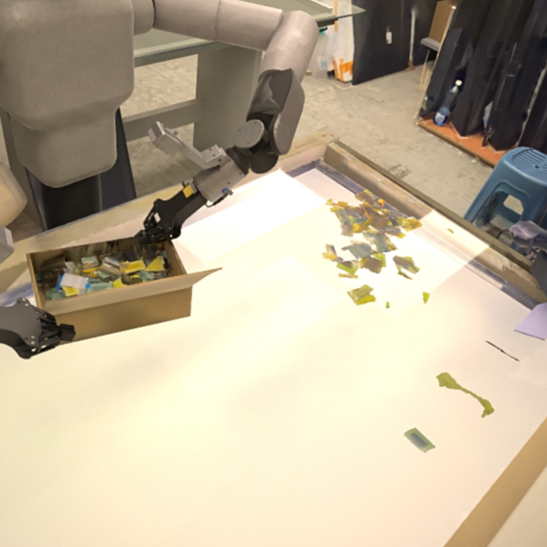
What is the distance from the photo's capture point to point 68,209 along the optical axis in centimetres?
128.7

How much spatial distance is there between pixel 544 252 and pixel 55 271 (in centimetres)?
96.1

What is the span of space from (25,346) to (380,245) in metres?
0.74

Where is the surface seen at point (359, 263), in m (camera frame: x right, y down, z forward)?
(0.175, -0.019, 1.184)

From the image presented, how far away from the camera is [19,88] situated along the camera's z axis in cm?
101.2

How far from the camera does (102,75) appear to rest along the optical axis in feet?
3.61

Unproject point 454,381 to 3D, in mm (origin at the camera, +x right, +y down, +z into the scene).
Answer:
(307, 184, 993)

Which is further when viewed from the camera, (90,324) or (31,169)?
(31,169)

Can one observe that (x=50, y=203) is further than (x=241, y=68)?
No

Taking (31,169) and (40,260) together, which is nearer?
(40,260)

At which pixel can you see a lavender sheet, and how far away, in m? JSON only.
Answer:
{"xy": [542, 322], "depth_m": 1.134}

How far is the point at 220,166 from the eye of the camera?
98.8cm

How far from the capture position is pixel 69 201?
4.179ft

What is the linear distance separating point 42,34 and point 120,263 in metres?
0.40

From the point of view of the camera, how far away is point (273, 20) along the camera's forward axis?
45.48 inches

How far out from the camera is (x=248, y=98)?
259.7 cm

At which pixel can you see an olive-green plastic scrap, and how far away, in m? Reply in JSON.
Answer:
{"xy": [446, 378], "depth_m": 0.996}

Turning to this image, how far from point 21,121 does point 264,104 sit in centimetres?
44.5

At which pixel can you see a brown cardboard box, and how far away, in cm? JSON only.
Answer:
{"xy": [124, 308], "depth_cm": 93.8}

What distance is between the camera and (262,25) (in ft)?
3.79
